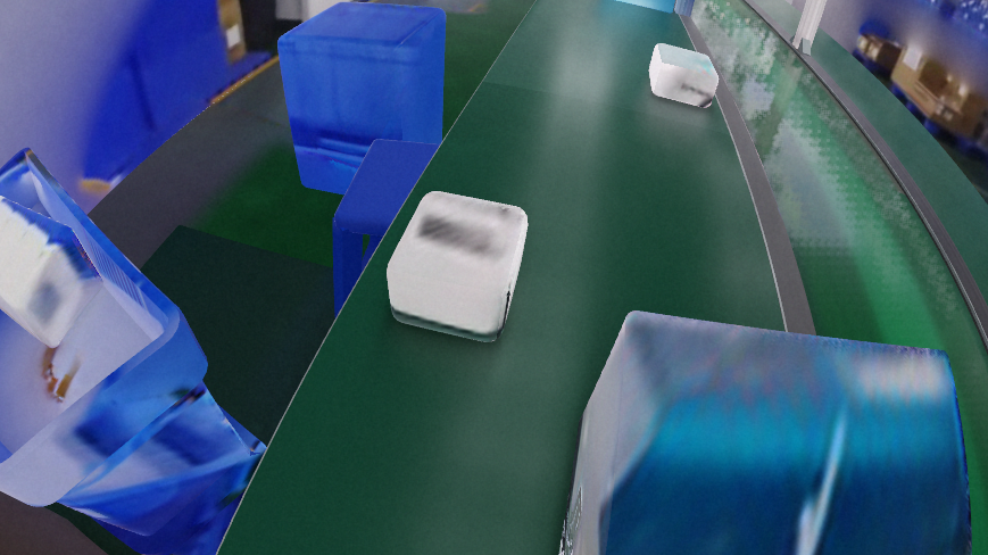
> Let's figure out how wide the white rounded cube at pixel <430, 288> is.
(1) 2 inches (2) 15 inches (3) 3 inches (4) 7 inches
3
